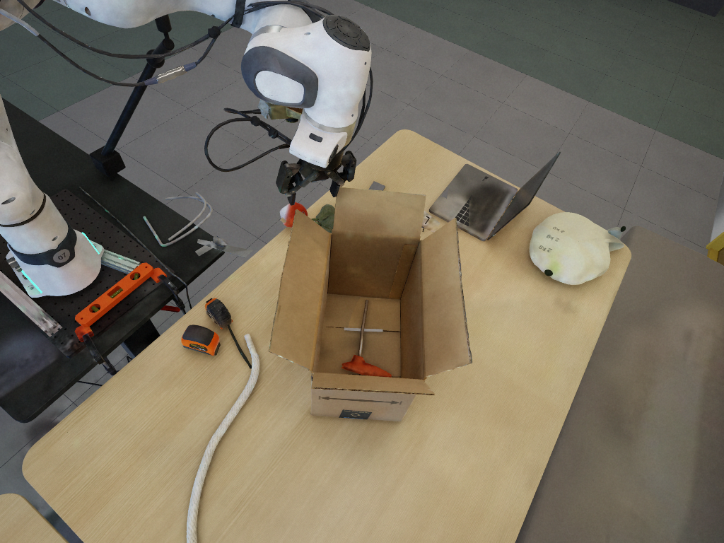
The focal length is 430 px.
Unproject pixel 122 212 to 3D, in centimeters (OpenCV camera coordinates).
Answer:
(-68.0, -16.8, 120.9)

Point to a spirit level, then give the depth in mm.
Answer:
(107, 297), 1010 mm

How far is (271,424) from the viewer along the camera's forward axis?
953 mm

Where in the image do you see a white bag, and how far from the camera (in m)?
(565, 249), 1.283 m

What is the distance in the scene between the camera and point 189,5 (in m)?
0.619

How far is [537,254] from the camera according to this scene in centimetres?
128.5

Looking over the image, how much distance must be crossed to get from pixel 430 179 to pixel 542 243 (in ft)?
1.394

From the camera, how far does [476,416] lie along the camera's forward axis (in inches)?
39.97

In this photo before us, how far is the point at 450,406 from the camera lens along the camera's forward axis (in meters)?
1.022

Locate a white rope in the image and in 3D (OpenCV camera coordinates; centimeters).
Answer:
(210, 449), at (-31.9, 37.4, 89.4)

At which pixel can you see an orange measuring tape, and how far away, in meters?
(191,336), 0.967 meters

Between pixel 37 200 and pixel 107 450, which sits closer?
pixel 37 200

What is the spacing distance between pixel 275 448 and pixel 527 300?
79.2 centimetres

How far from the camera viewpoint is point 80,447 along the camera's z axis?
885 millimetres

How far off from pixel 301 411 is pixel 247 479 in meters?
0.174

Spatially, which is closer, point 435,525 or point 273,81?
point 273,81

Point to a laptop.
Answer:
(481, 201)

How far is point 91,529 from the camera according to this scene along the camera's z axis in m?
0.809

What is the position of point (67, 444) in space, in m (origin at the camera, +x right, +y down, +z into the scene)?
(-0.613, 0.360, 0.885)

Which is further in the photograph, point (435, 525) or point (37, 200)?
point (435, 525)

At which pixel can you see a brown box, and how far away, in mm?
[410, 315], 983 mm

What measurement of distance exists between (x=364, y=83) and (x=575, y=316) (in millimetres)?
940

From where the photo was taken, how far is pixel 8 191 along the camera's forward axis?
27.47 inches
